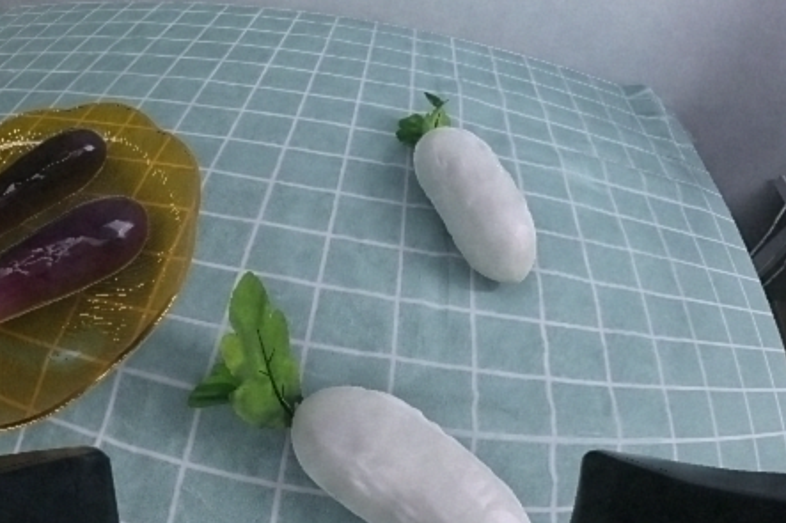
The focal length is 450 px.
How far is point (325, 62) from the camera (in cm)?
42.8
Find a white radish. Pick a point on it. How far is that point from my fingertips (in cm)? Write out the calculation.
Where the fingertips would meet: at (345, 517), depth ≈ 6.6 cm
White radish: at (490, 241), depth ≈ 25.7 cm
Ahead = object depth - fingertip depth = 25.7 - 6.6 = 19.1 cm
Right of the fingertips ≈ 8.0 cm
Down from the fingertips ≈ -4.6 cm
Straight-line distance = √(ahead² + right² + down²) = √(19.1² + 8.0² + (-4.6)²) = 21.2 cm
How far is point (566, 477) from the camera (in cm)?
20.6
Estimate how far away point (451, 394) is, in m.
0.231
